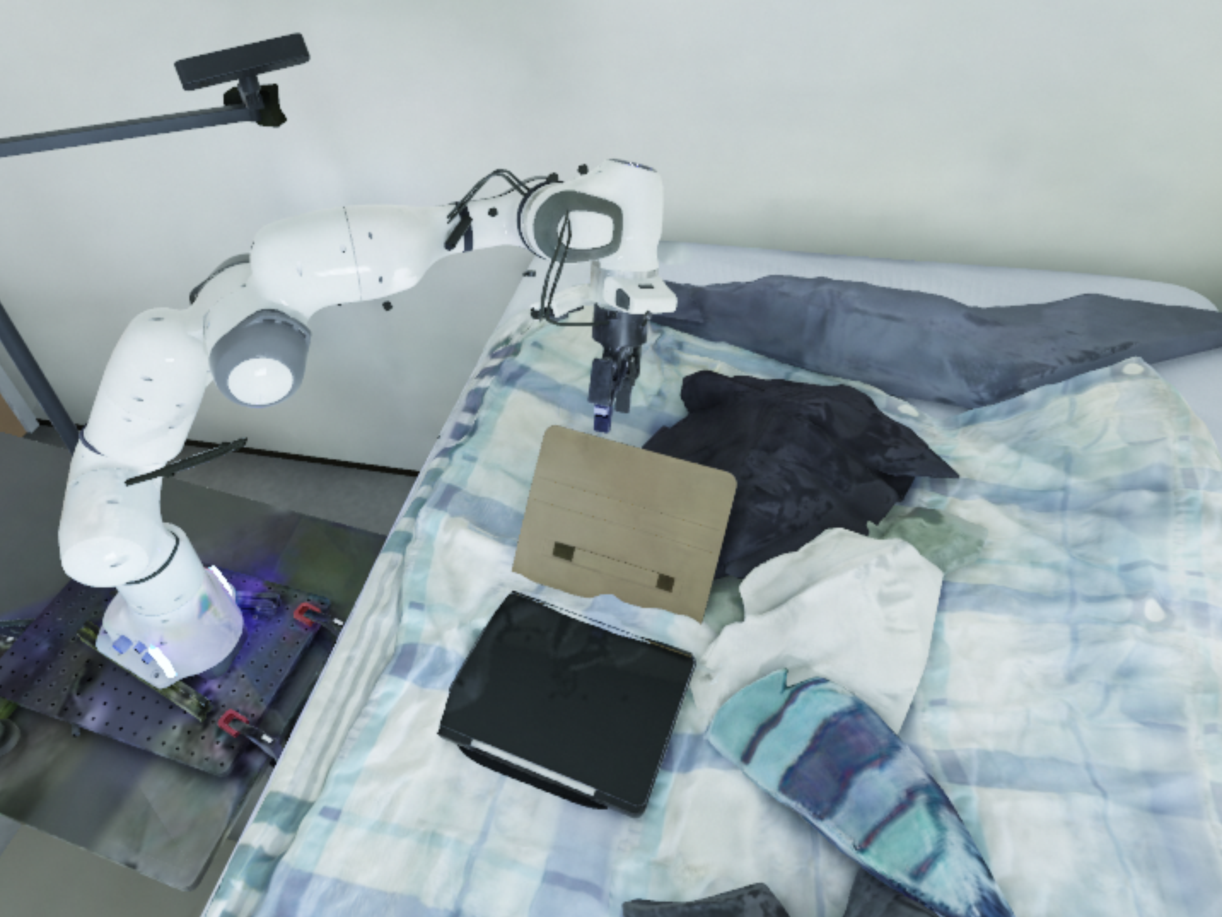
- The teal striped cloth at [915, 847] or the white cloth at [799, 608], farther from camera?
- the white cloth
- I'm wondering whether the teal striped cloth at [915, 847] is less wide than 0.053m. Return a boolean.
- false
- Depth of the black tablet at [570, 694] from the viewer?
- 1.088m
